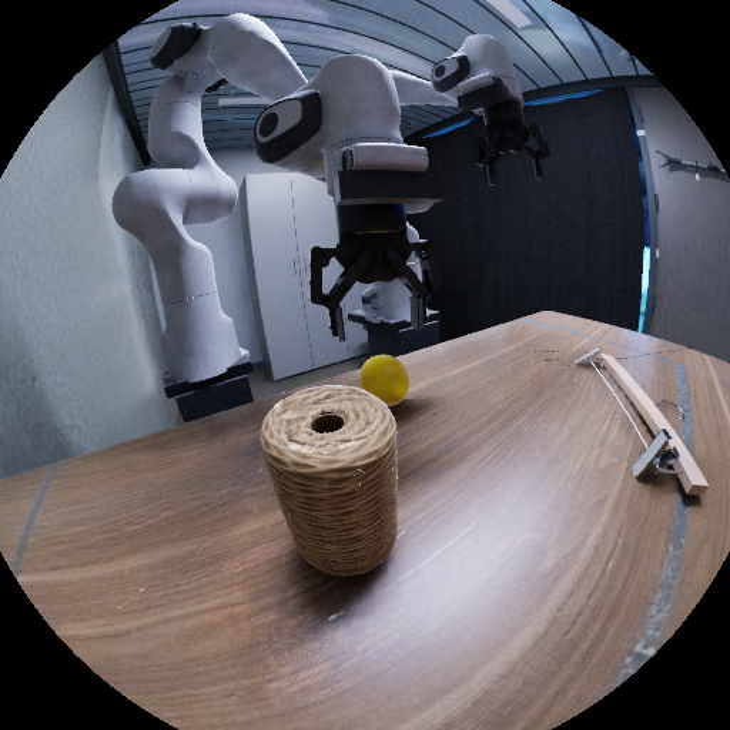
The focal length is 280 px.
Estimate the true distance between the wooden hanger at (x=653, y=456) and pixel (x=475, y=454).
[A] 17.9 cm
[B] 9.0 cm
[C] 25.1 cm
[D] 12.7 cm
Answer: A
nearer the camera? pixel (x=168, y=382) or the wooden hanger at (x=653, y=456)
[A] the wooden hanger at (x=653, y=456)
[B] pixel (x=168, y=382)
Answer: A
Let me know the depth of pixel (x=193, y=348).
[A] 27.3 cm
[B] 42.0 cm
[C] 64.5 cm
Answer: B
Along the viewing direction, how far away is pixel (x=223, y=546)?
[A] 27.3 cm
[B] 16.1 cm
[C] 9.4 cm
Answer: B
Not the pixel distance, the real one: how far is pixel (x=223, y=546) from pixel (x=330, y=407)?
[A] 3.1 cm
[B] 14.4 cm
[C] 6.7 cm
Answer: B
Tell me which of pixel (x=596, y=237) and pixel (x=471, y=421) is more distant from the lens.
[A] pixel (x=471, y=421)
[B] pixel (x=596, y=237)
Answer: B
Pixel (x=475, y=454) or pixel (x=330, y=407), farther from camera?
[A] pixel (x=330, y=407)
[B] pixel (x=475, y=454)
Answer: B
